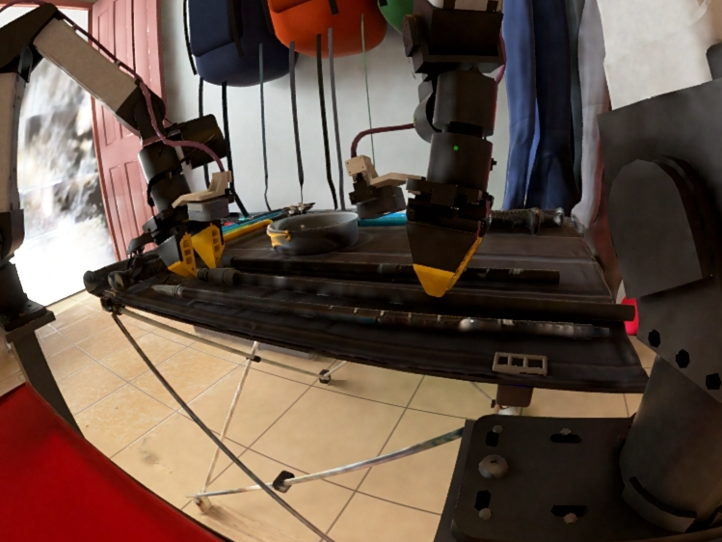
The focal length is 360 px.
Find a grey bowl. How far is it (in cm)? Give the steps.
Position in the image: (283, 237)
Edges: (272, 240), (357, 227)
Apparent span = sqrt((357 - 272)^2 + (240 - 227)^2) = 86 px
Physical span: about 13.9 cm
Depth = focal length * physical span / apparent span = 360 * 13.9 / 86 = 58.2 cm
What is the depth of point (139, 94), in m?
0.42
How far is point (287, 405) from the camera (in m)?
0.96
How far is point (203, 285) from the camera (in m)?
0.48
